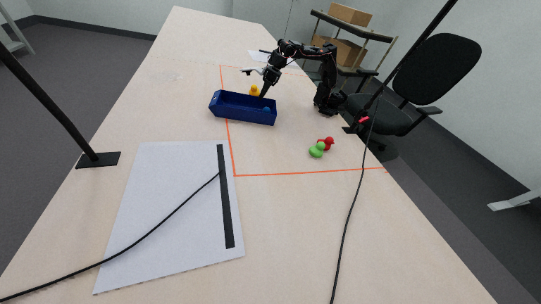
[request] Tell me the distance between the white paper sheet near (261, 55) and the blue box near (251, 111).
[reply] About 722 millimeters apart.
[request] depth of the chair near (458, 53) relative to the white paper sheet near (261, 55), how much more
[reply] 254 millimeters more distance.
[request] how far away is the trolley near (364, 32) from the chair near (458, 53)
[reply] Around 750 millimeters.
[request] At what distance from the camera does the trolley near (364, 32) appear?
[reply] Depth: 1641 millimeters.
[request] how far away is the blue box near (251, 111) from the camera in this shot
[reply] The camera is 540 millimeters from the blue box near (251, 111).
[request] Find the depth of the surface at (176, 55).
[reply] Estimated at 812 millimeters.
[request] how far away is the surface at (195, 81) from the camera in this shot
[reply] About 679 millimeters from the camera.
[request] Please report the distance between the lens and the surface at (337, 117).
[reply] The camera is 733 millimeters from the surface at (337, 117).
